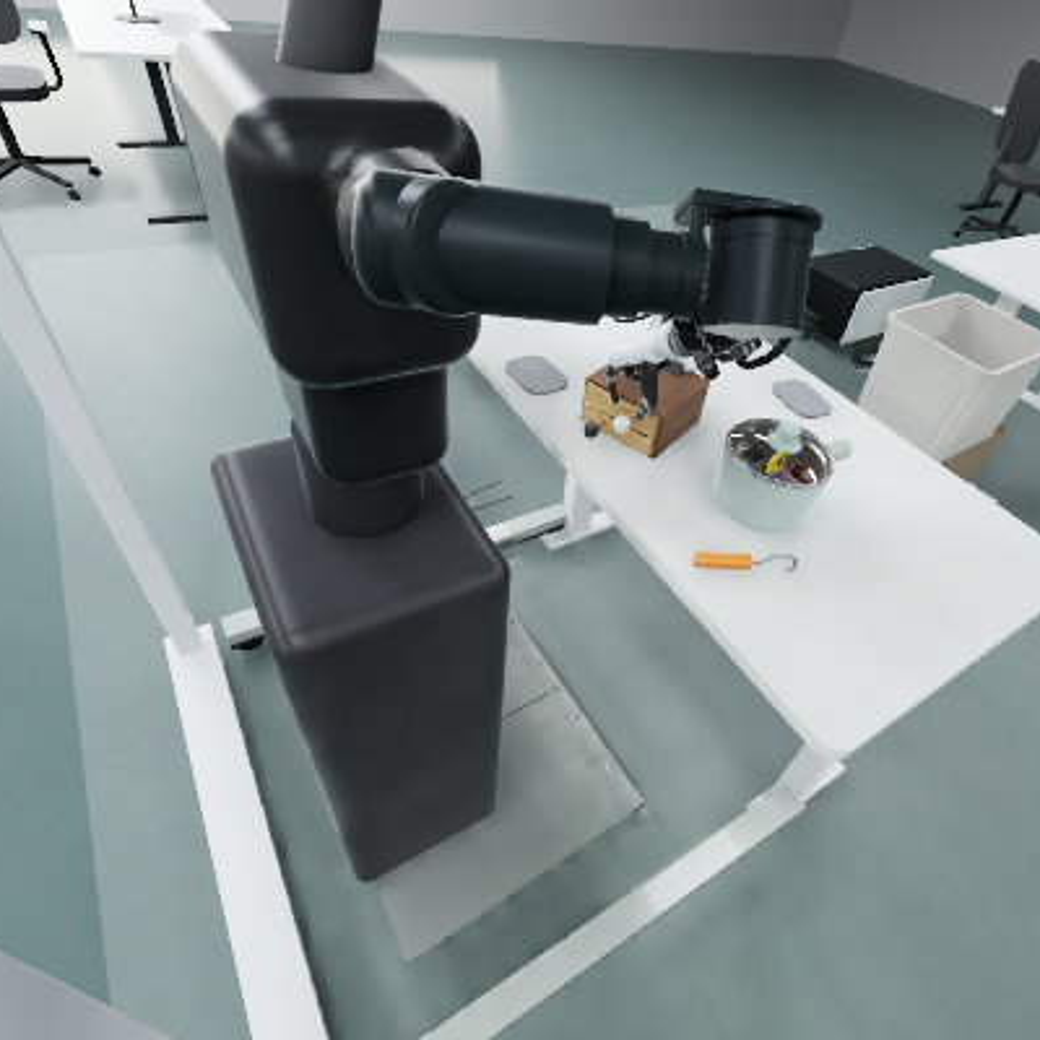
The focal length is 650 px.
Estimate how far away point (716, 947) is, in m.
1.31
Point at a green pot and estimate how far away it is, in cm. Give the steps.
Position in the image: (776, 508)
Edges: (717, 470), (810, 511)
Size in the image = sqrt((810 - 717)**2 + (511 - 470)**2) = 102 px
True size ~ 14.3 cm
Depth = focal length * true size / size in the image = 650 * 14.3 / 102 = 91.1 cm
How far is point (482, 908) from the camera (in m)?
1.25
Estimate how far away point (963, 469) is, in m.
2.32
